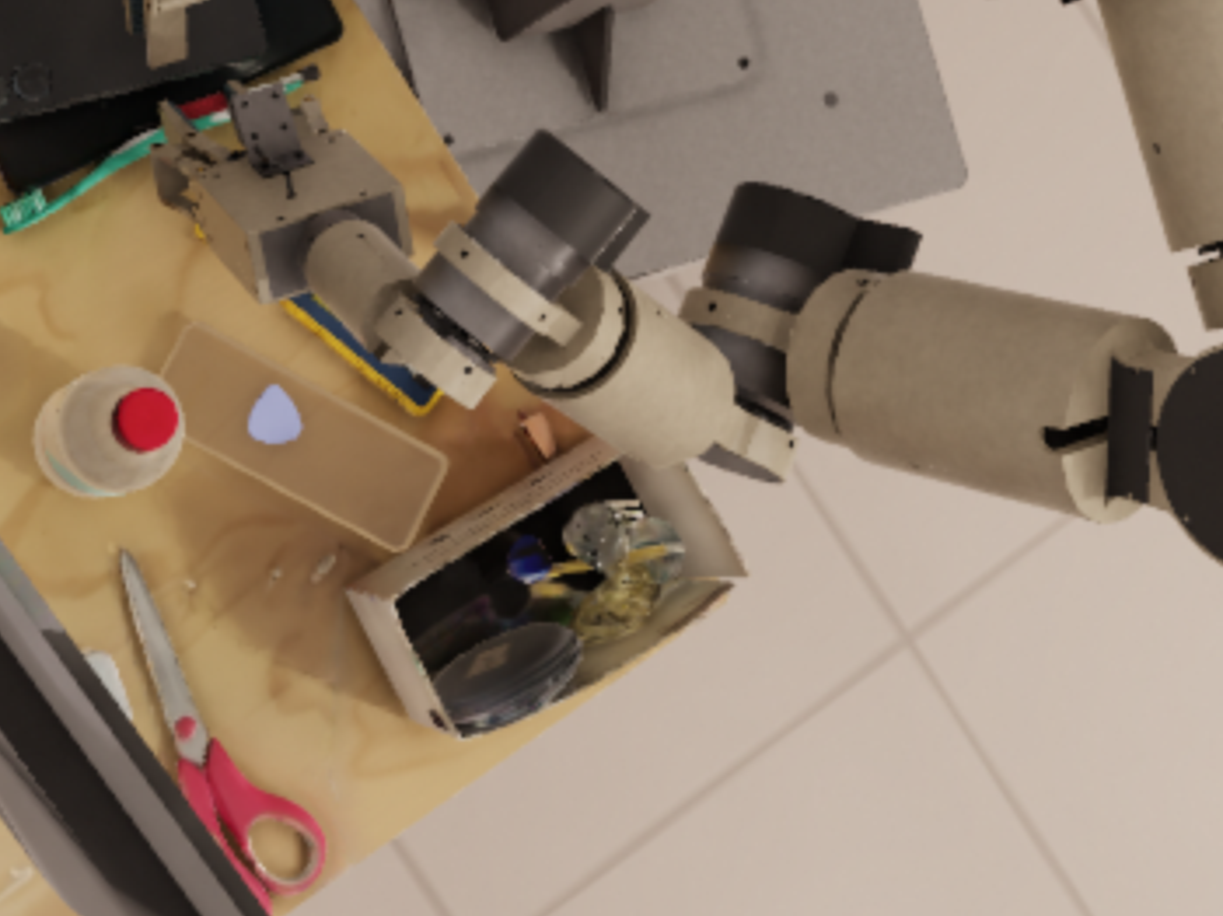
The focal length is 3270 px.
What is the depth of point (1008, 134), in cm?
278.6
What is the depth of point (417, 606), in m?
1.814
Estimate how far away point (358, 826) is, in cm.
181.5
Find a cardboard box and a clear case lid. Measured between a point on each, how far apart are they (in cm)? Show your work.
Cardboard box: pixel (368, 599), depth: about 177.8 cm
Clear case lid: pixel (326, 477), depth: about 183.0 cm
Gap across the image: about 6.8 cm
Depth gap = 183.0 - 177.8 = 5.2 cm
Total distance = sqrt(gap across the image^2 + depth gap^2) = sqrt(6.8^2 + 5.2^2) = 8.6 cm
